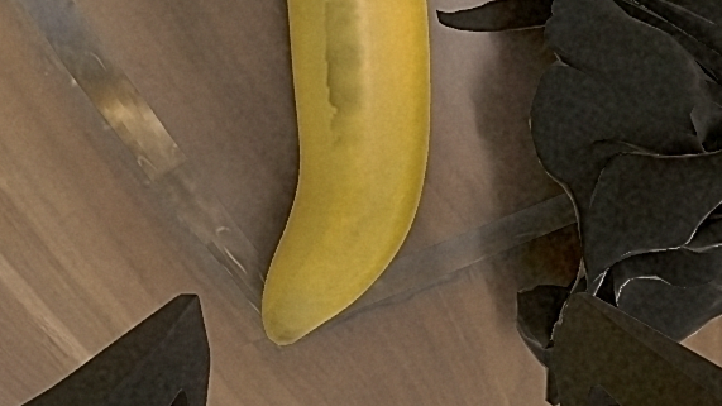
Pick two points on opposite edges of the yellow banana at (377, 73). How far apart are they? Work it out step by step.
True size ≈ 3.7 cm
Endpoints: (293, 69), (429, 76)
Size in pixels = √((429 − 293)² + (76 − 69)²) = 136 px
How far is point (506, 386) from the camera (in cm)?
25.2
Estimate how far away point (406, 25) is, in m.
0.132
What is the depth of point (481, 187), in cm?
19.2
